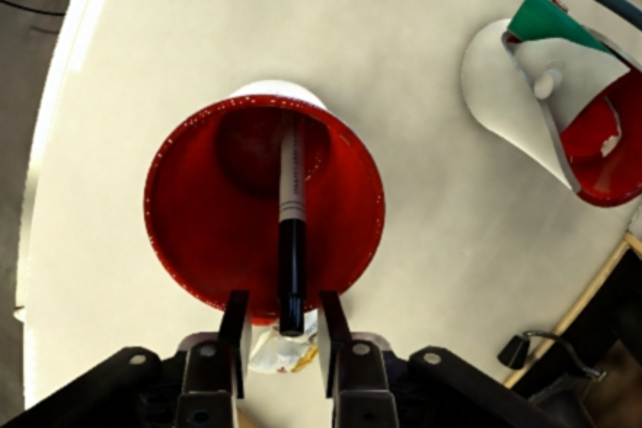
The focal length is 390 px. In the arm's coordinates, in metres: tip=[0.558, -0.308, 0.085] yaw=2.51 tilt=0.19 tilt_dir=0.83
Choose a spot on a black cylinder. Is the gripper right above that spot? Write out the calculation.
Black cylinder: at (641, 318)
Spot straight below the gripper: (282, 308)
Offset right in the image ≈ 0.335 m
Offset up in the image ≈ -0.093 m
Image right, in the arm's axes = (cos(yaw), sin(yaw)) = (cos(2.51), sin(2.51)) = (-0.807, 0.590)
Image up, in the arm's axes = (-sin(yaw), cos(yaw)) = (-0.590, -0.807)
Move = offset right × image right + offset up × image up = 0.335 × (-0.807, 0.590) + (-0.093) × (-0.590, -0.807) = (-0.215, 0.273) m
Goal = tip + move = (0.558, -0.308) + (-0.215, 0.273) = (0.343, -0.035) m
Distance to move = √((-0.215)² + 0.273²) = 0.347 m
Lined up (within 0.02 m)? 0.347 ≥ 0.02, so no
